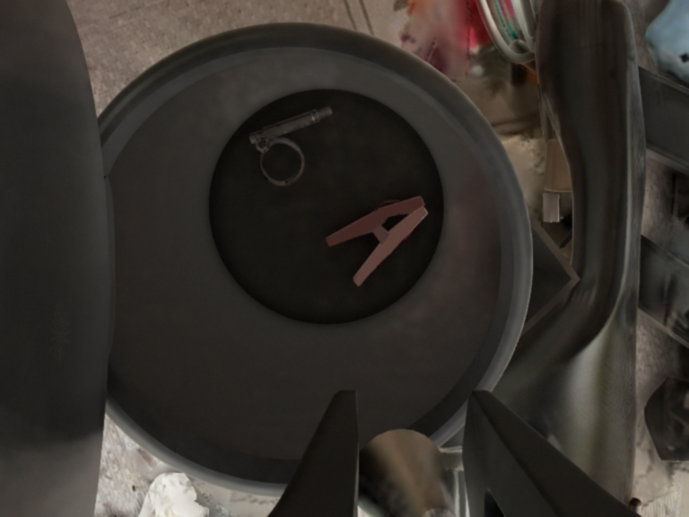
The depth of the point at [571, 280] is 16.2 centimetres.
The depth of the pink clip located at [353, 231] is 33.3 centimetres.
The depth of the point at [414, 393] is 19.6 centimetres.
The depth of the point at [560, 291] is 16.3 centimetres.
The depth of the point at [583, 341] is 27.8 centimetres.
